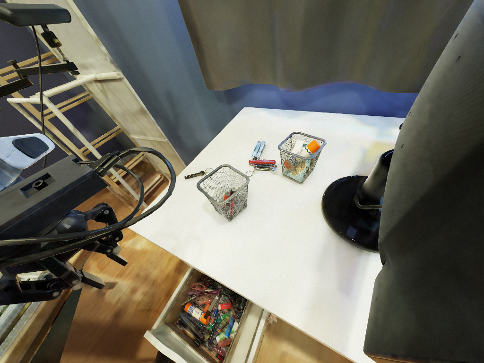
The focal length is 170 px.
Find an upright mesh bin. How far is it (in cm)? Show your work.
Location: (311, 170)
Endpoints: (286, 177), (307, 134)
Apparent size = √((307 - 286)² + (177 - 134)²) = 48 px
Actual size ≈ 13.3 cm
Depth = focal length · actual size / apparent size = 170 · 13.3 / 48 = 47.1 cm
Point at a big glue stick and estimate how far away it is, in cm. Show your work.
Location: (192, 311)
Endpoints: (185, 305), (208, 321)
Apparent size = √((208 - 185)² + (321 - 305)²) = 28 px
Actual size ≈ 9.9 cm
Depth = focal length · actual size / apparent size = 170 · 9.9 / 28 = 60.1 cm
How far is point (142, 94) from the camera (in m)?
1.184
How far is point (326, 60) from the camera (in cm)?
54.8
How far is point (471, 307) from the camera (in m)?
0.083
